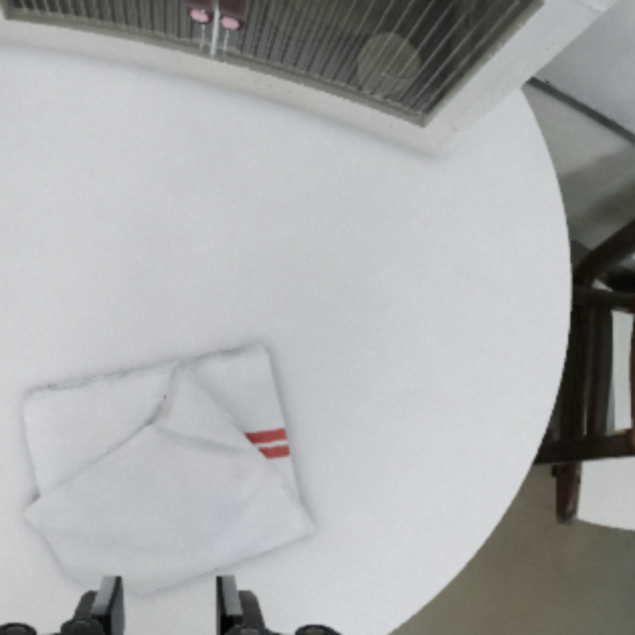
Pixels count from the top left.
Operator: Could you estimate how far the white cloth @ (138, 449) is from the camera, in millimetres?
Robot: Roughly 457 mm
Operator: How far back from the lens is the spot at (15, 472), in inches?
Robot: Roughly 17.3 in
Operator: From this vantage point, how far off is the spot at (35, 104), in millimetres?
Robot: Roughly 477 mm
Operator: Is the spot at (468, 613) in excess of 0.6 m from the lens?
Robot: Yep
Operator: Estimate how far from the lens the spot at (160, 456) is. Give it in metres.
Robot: Roughly 0.461 m
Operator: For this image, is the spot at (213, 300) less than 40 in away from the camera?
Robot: Yep
